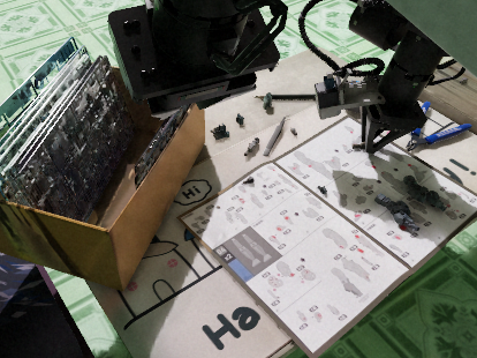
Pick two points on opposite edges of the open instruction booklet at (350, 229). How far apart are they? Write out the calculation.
Actual size ~ 25.8 cm
Endpoints: (282, 153), (400, 285)
Apparent size = sqrt((400 - 282)**2 + (285 - 153)**2) = 177 px
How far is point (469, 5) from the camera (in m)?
0.134
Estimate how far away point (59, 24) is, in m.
1.668
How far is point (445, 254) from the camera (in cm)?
97.0
